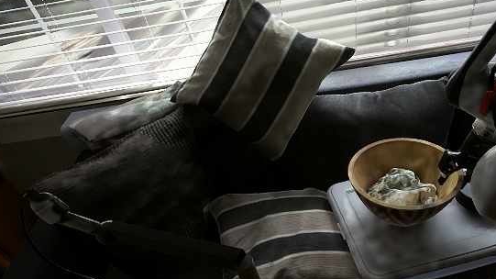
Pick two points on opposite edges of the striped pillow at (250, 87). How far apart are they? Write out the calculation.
Real span ≈ 37.0 cm
Opposite edges: (228, 126), (288, 24)
Span in pixels = √((288 − 228)² + (126 − 24)²) = 118 px
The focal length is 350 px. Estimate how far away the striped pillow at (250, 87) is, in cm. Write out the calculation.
Depth = focal length × real span ÷ span in pixels = 350 × 37.0 ÷ 118 = 109.7 cm
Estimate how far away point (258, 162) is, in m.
1.340
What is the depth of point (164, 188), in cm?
109.5
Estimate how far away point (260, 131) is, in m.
1.135
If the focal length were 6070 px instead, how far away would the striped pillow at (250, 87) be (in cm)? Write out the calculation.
Depth = focal length × real span ÷ span in pixels = 6070 × 37.0 ÷ 118 = 1903.3 cm
